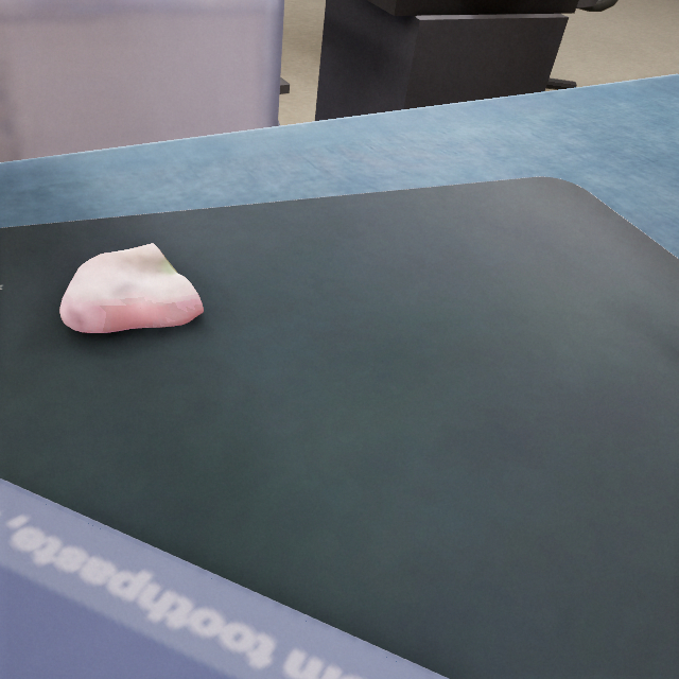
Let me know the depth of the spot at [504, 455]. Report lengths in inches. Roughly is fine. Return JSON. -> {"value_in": 6}
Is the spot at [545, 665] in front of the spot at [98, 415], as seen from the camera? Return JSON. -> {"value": true}
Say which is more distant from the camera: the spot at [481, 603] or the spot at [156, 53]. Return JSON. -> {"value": "spot at [156, 53]"}
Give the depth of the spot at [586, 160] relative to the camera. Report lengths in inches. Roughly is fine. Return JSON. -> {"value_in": 11}
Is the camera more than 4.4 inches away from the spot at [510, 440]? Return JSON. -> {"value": true}
